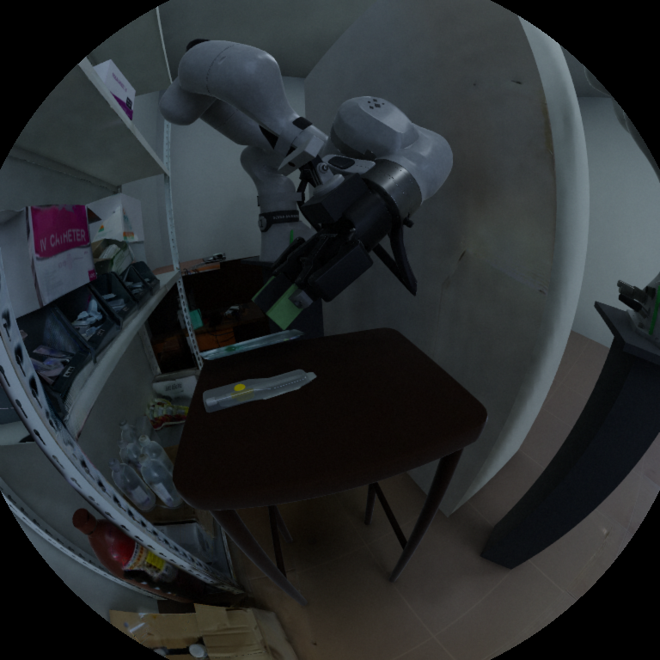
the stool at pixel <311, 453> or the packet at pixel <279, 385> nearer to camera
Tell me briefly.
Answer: The stool is the nearer one.
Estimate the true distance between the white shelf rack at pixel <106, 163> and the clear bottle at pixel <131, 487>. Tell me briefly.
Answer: I get 108.7 centimeters.
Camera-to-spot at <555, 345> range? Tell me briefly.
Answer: The spot at <555, 345> sits about 49.8 centimeters away.
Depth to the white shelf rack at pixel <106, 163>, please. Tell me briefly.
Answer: That's 52.5 centimeters.
